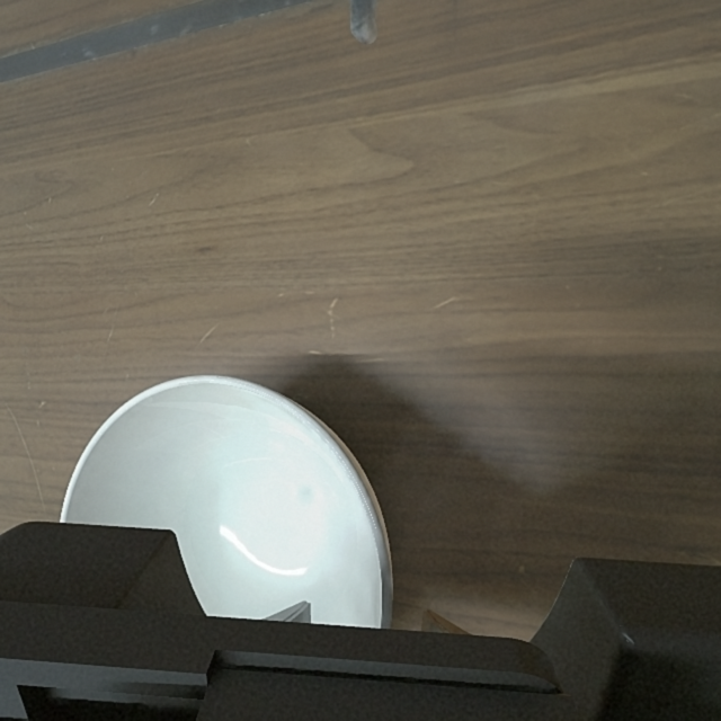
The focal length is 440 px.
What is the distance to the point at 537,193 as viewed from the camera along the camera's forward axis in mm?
190

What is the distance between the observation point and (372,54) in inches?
8.55

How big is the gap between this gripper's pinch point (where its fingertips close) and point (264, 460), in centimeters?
9.1

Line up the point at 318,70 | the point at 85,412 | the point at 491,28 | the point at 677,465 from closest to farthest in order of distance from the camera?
the point at 677,465
the point at 491,28
the point at 318,70
the point at 85,412

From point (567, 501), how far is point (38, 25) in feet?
1.398

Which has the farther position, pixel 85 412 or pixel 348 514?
pixel 85 412

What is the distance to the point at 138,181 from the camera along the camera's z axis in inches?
10.20

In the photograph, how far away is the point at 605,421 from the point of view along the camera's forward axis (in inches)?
6.98

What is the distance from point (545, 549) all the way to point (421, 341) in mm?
101

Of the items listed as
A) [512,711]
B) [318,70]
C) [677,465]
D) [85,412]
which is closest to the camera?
[512,711]

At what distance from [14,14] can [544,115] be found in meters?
0.361

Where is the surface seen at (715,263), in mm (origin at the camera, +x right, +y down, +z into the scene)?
(137, -37, 169)

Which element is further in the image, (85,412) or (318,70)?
(85,412)

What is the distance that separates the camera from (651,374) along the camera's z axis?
17.3 centimetres

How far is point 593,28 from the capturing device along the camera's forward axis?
18.7 centimetres

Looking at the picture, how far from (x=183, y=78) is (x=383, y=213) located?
0.498ft

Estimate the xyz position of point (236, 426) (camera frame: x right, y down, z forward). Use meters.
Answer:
(-0.058, 0.031, 0.204)

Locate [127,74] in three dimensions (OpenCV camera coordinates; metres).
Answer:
(-0.141, -0.173, 0.266)

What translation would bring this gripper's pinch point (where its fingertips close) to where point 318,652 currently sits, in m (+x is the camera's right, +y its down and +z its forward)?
(-0.005, -0.061, -0.109)

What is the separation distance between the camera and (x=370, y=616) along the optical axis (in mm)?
163

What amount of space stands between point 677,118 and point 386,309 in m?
0.139

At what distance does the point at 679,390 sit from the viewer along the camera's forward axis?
0.170 m

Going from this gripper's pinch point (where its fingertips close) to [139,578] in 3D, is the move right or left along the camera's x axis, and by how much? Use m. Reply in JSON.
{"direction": "left", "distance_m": 0.024}

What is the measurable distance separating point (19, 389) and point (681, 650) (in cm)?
34.5

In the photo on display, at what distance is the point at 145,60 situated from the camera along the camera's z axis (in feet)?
0.860

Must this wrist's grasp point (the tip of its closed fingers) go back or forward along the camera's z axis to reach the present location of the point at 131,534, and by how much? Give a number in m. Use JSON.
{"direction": "back", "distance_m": 0.096}

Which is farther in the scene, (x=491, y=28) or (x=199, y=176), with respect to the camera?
(x=199, y=176)
